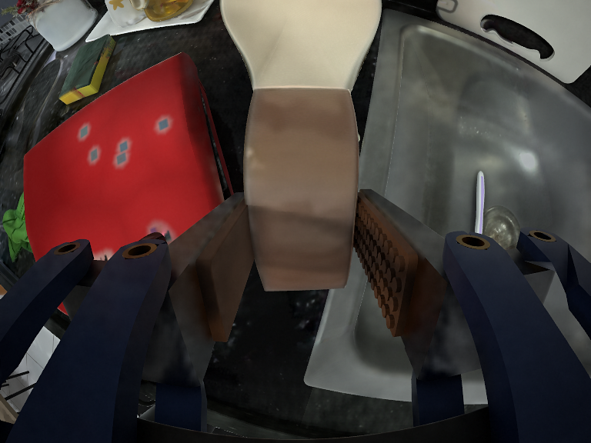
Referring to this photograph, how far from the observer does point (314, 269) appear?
0.098 metres

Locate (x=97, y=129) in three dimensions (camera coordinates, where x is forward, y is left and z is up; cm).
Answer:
(17.8, 16.6, 7.7)

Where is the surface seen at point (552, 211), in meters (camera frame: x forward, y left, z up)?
(0.359, -0.493, 0.018)

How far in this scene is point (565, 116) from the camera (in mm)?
283

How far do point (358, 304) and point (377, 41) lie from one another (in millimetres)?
304

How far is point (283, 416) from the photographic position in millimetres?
211

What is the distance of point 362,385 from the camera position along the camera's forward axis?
21.1cm

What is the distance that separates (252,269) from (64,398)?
229 millimetres

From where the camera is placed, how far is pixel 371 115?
25.6cm

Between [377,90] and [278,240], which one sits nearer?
[278,240]

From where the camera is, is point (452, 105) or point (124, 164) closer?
point (124, 164)

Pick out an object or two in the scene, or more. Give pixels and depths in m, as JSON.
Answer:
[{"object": "white rectangular tray", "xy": [200, 8], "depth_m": 0.305}, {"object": "white utensil crock", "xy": [57, 29], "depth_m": 0.277}]

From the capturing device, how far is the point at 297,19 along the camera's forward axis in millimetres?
134

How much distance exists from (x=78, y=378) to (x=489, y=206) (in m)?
0.497

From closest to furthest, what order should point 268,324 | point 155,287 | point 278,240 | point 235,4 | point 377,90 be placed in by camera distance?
point 155,287 < point 278,240 < point 235,4 < point 268,324 < point 377,90

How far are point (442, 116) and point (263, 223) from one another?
17.29 inches

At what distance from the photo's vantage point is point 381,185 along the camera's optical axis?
243 mm

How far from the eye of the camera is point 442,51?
30.4cm
